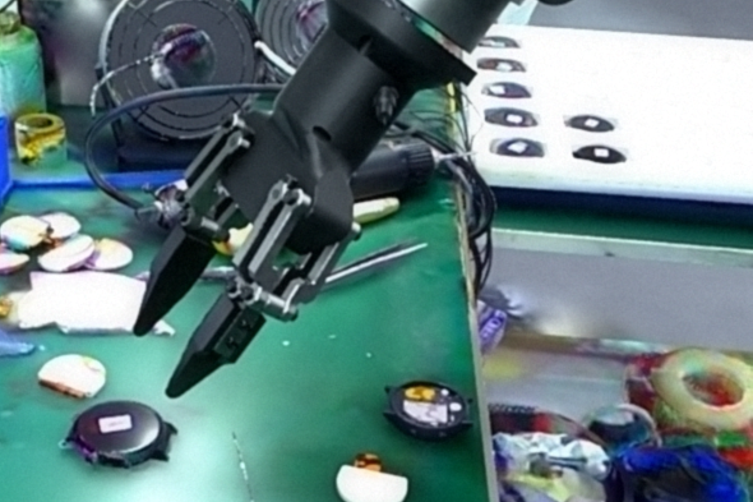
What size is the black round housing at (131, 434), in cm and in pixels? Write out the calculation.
Actual size ≈ 4.9 cm
Endpoints: (70, 429), (169, 438)
Size in the image = √((169 − 70)² + (438 − 429)²) = 99 px
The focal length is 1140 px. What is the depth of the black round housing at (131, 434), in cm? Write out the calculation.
Distance from the camera = focal length × actual size ÷ size in the image = 1140 × 4.9 ÷ 99 = 56.4 cm
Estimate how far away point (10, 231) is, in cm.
71.3
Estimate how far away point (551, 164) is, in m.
1.034
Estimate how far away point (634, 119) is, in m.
1.117
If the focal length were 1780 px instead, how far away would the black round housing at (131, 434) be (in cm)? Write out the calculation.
Distance from the camera = focal length × actual size ÷ size in the image = 1780 × 4.9 ÷ 99 = 88.1 cm
